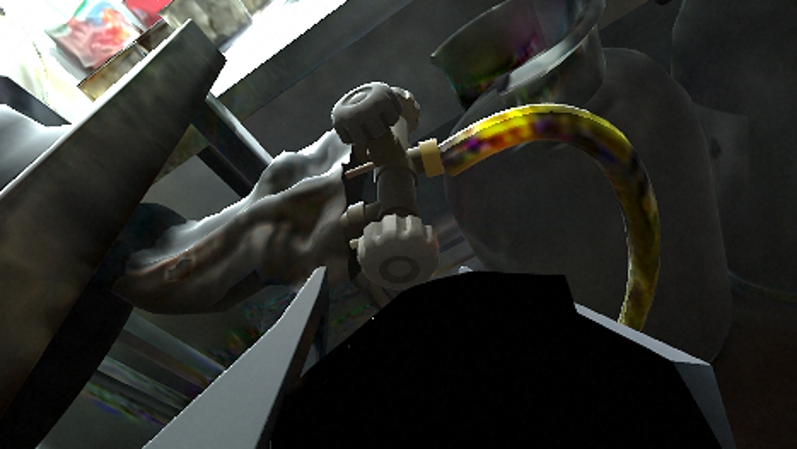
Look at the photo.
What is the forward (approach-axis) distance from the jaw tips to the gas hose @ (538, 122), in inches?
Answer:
Roughly 2.5 in ahead of the tips.
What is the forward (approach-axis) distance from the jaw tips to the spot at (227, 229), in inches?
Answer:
Roughly 2.0 in ahead of the tips.
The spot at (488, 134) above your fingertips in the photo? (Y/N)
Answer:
Y.
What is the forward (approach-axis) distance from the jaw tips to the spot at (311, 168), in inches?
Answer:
Roughly 3.8 in ahead of the tips.
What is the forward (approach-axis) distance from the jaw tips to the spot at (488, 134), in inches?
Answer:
Roughly 2.5 in ahead of the tips.
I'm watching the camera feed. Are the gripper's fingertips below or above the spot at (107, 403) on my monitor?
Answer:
The gripper's fingertips appear above the spot at (107, 403) in the image.
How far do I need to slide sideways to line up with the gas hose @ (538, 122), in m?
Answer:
Just about 0.061 m right.
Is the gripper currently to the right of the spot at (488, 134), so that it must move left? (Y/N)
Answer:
N
